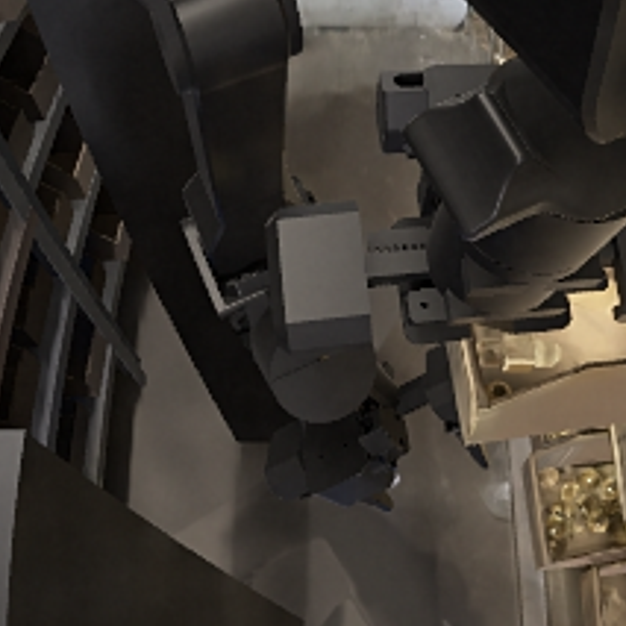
- Find which of the point at (248, 251) and the point at (260, 69) lies farther from the camera.
= point at (248, 251)
- please estimate depth for the point at (395, 110)
Answer in inches. Leave out the unit.
= 10.4
- In this picture, how far from the camera is the point at (574, 186)? Answer in inches. Leave out the unit.
= 6.3
- For this image, determine the depth of the point at (230, 245). Answer in inches. Leave out the unit.
= 15.2
- The point at (615, 521) is how far from the camera? Answer in inches. Leave out the unit.
= 28.3
- Does the point at (86, 4) sit beyond the 30 in mark from the camera?
= No
